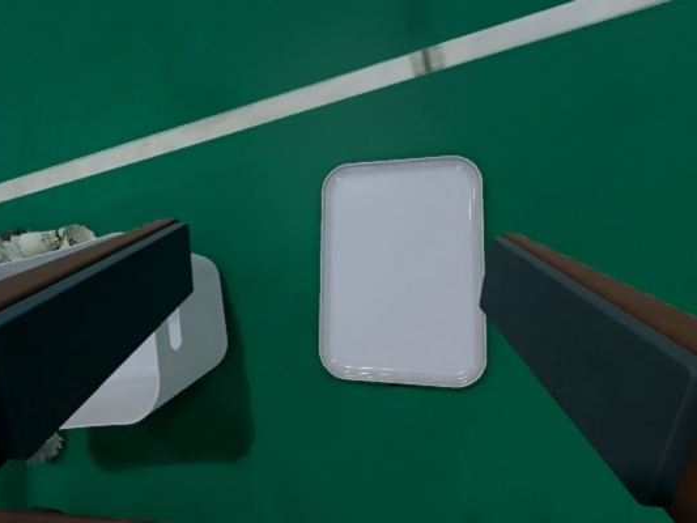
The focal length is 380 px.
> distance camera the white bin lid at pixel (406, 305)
I'd say 58.5 cm.
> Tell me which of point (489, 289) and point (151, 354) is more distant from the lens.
It would be point (151, 354).
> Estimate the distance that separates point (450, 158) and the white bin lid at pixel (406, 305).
I get 22.9 cm.
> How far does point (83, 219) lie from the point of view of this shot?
About 72.6 cm.
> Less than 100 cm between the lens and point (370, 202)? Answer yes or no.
Yes
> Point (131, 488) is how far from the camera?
That's 64.6 cm.
